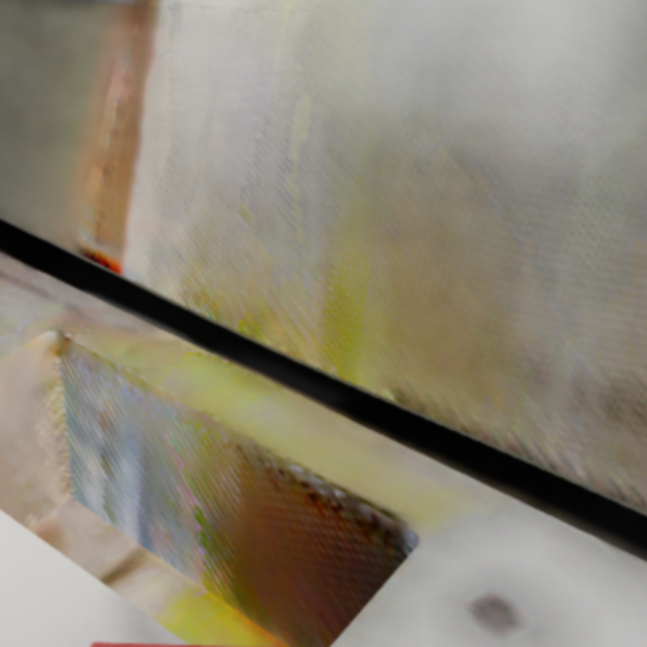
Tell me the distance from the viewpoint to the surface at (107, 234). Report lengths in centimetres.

approx. 18.5 centimetres

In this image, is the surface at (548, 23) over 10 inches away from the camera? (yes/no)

no

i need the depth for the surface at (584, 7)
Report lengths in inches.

approx. 4.9 inches

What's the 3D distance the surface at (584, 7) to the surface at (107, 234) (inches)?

approx. 3.8 inches

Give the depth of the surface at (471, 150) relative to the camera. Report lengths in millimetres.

approx. 137 millimetres

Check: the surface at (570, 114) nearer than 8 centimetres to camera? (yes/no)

no

